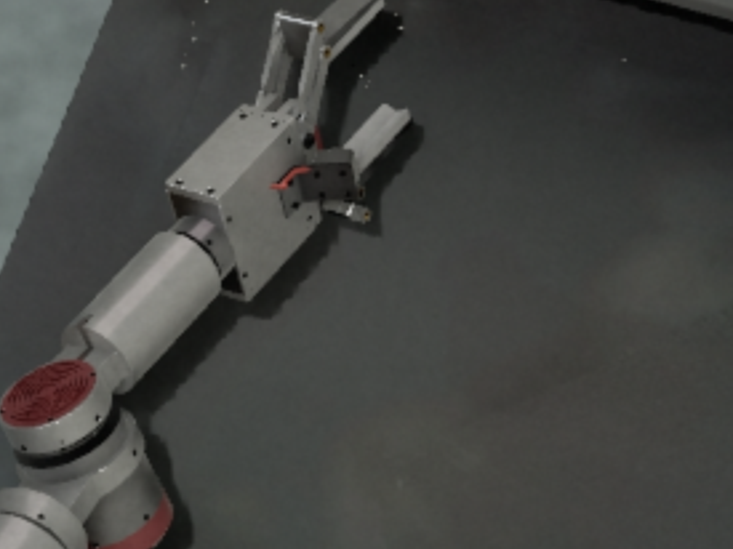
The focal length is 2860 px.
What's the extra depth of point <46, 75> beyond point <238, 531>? 1.01 m.
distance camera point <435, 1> 2.05 m.
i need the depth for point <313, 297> 1.94 m.
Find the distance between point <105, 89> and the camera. 2.01 m.
